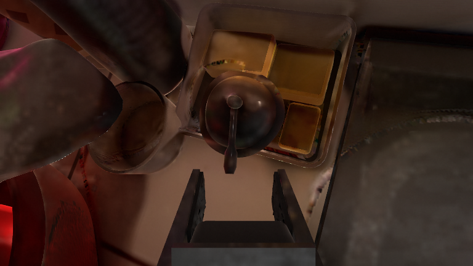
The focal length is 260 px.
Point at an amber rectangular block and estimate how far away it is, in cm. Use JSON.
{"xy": [316, 64], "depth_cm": 18.6}
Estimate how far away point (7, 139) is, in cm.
9.9
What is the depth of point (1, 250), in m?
0.177
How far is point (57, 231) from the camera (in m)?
0.161
